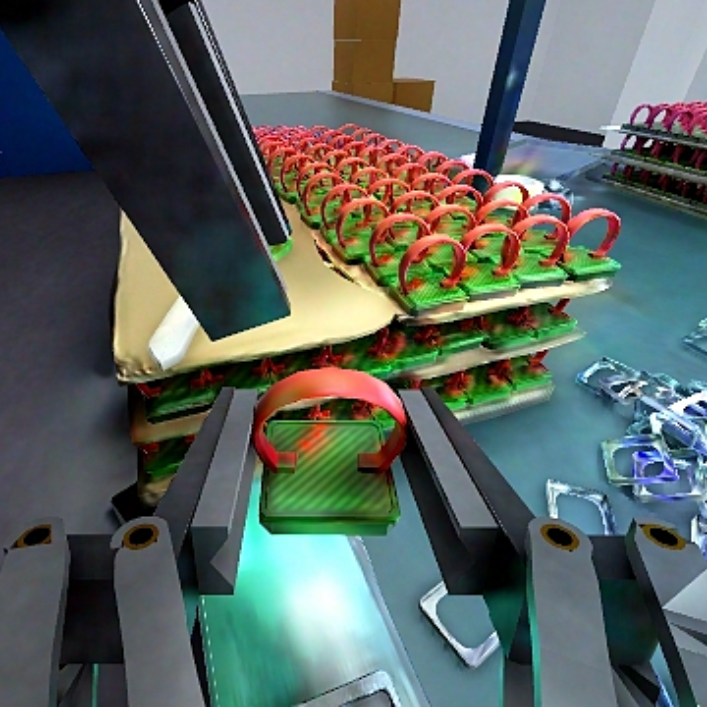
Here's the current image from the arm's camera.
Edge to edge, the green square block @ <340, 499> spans 1.8 inches.
